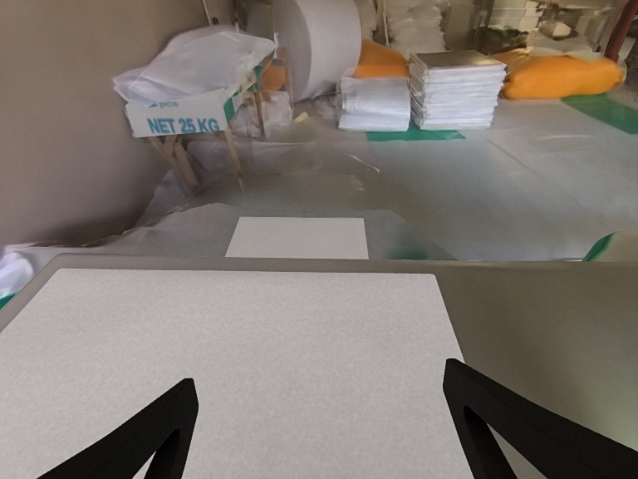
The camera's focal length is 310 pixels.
Which is closer to the camera if you compare point column 158, row 476 and point column 50, row 345? point column 158, row 476
how far away is point column 162, row 406 from the camera in this shot
Measure in m. Just the number. 0.086
Need the camera-distance difference: point column 360, row 251 minus point column 419, row 345. Measure in m. Just the number. 0.658
the depth at point column 96, row 330 (m)? Just the number. 0.291
Guess how far point column 8, row 379 is from the lens. Measure in m. Just the number. 0.257
